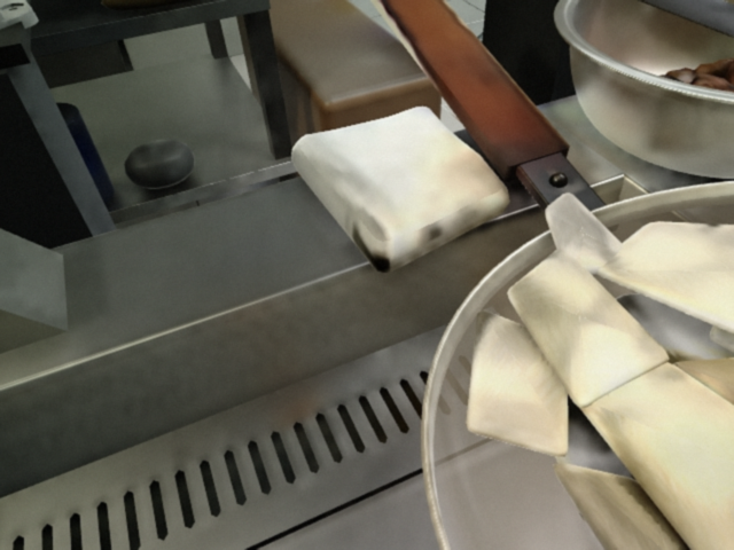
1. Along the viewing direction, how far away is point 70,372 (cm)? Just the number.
22.2
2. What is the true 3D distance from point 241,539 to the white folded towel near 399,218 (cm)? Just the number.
15.2
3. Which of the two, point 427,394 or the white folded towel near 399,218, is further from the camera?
white folded towel near 399,218
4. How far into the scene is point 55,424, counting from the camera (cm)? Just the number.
23.6
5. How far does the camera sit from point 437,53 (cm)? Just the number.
33.0
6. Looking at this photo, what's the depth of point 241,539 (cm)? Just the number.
23.3
